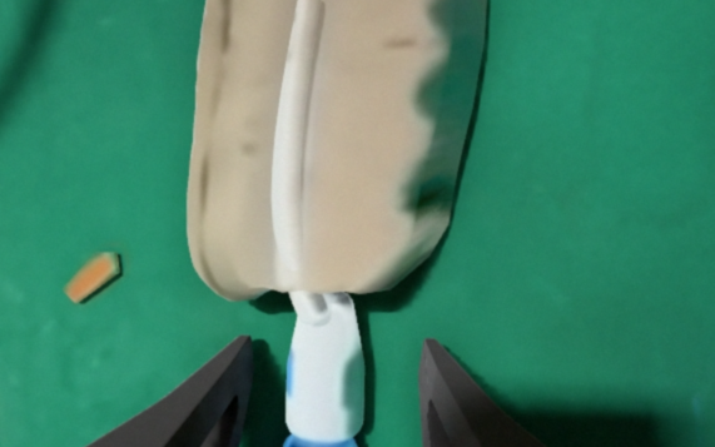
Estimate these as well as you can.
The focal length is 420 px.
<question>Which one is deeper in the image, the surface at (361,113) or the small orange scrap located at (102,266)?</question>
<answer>the small orange scrap located at (102,266)</answer>
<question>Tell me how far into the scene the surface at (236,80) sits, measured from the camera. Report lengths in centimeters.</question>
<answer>around 9.3 cm</answer>
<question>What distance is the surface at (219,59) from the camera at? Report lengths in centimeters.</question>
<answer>around 9.5 cm</answer>
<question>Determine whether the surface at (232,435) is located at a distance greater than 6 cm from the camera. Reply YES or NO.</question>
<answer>YES</answer>
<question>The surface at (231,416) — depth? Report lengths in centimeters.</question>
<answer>around 9.8 cm</answer>
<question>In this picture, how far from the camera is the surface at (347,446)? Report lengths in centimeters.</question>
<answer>around 10.4 cm</answer>
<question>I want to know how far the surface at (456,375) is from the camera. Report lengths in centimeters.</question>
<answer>around 8.7 cm</answer>
